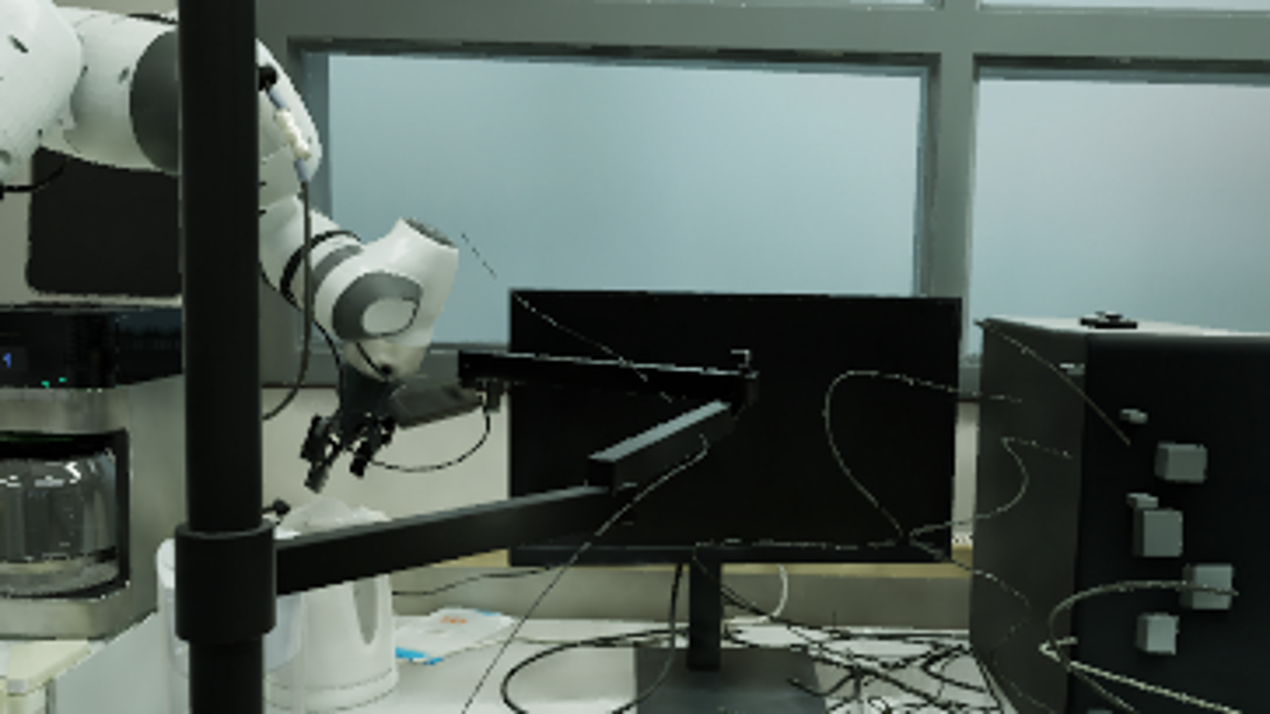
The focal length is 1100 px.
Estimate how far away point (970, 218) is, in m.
1.668
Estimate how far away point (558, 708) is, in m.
1.365
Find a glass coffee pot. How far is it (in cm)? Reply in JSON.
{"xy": [50, 523], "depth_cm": 117.8}
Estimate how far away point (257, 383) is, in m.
0.507
